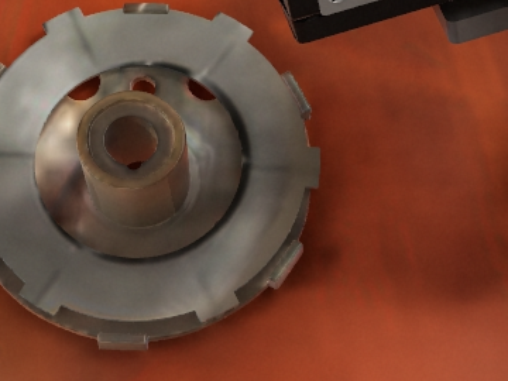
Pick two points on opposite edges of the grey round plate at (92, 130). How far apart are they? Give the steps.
Physical span ~ 5.2 cm
Edge pixels: (52, 217), (225, 109)
Span in pixels = sqrt((225 - 52)**2 + (217 - 109)**2) = 204 px
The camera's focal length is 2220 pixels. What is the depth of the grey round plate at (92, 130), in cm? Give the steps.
Depth = focal length * physical span / span in pixels = 2220 * 5.2 / 204 = 56.6 cm
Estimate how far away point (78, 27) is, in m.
0.569
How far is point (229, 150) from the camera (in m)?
0.557
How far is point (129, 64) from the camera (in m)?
0.564
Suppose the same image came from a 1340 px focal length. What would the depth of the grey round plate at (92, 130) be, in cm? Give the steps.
Depth = focal length * physical span / span in pixels = 1340 * 5.2 / 204 = 34.2 cm
